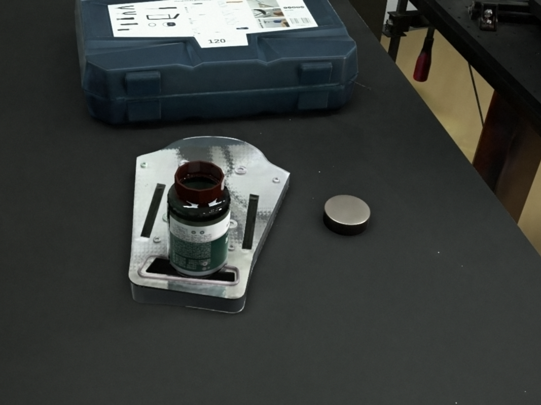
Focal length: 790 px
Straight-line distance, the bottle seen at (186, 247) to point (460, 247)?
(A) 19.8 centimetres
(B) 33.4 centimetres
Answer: B
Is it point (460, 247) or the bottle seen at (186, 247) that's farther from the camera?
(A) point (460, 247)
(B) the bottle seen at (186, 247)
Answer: A
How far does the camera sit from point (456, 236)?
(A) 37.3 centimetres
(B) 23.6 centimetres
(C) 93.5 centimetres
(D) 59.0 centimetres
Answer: C
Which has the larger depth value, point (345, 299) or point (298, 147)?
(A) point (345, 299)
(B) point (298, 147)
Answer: B
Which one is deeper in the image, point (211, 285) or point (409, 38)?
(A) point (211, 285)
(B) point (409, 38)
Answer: B
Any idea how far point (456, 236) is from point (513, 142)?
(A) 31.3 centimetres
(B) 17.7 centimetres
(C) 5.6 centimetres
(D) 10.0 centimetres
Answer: A
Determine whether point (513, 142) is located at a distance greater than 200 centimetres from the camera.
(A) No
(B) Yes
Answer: A
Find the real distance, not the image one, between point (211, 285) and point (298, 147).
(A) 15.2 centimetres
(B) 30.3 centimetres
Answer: B
